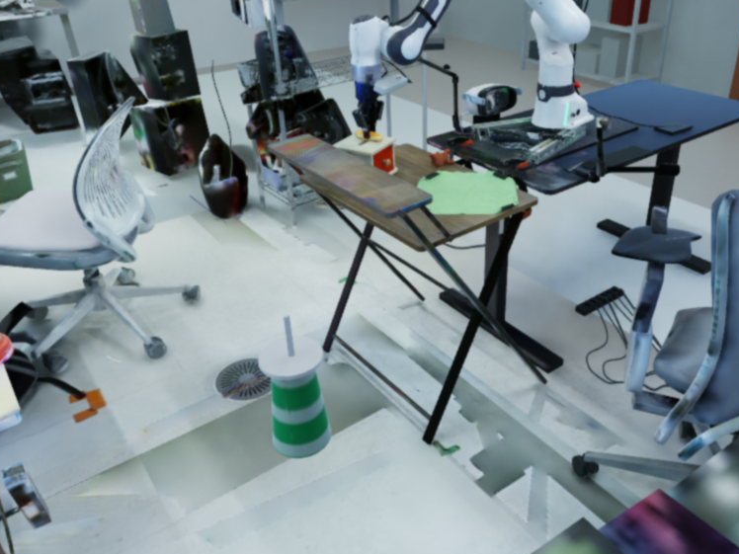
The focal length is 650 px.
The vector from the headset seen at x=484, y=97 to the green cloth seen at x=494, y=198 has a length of 0.53 m.
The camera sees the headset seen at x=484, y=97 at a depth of 2.21 m.
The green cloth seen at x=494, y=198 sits 1.86 m from the camera.
